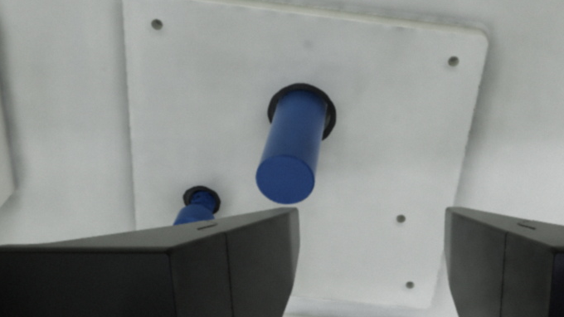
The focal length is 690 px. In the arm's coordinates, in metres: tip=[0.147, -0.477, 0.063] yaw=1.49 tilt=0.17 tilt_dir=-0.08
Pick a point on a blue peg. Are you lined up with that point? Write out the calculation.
Blue peg: pixel (303, 130)
Going straight down, the gripper lands at: (375, 103)
Offset right in the image ≈ -0.020 m
Offset up in the image ≈ 0.003 m
Image right, in the arm's axes = (cos(yaw), sin(yaw)) = (cos(1.49), sin(1.49)) = (0.081, 0.997)
Image up, in the arm's axes = (-sin(yaw), cos(yaw)) = (-0.997, 0.081)
Move = offset right × image right + offset up × image up = -0.020 × (0.081, 0.997) + 0.003 × (-0.997, 0.081) = (-0.005, -0.020) m
Target = tip + move = (0.147, -0.477) + (-0.005, -0.020) = (0.142, -0.497) m
Distance to move = √((-0.005)² + (-0.020)²) = 0.021 m
Lined up (within 0.02 m)? 0.021 ≥ 0.02, so no
